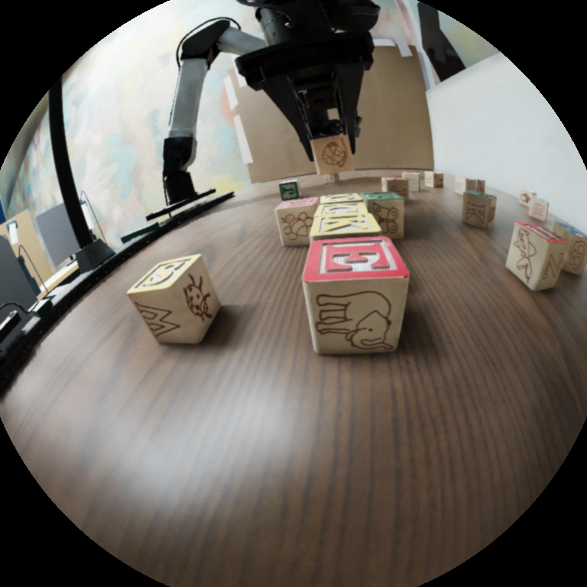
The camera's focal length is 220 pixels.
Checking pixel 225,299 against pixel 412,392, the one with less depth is pixel 412,392.
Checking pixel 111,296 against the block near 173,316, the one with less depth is the block near 173,316.
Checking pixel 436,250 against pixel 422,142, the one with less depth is pixel 436,250.
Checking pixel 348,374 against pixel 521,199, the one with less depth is pixel 348,374.
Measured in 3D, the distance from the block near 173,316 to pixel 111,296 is 14.7 cm.
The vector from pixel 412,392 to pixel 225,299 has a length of 9.9 cm.
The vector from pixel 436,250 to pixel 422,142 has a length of 90.4 cm.
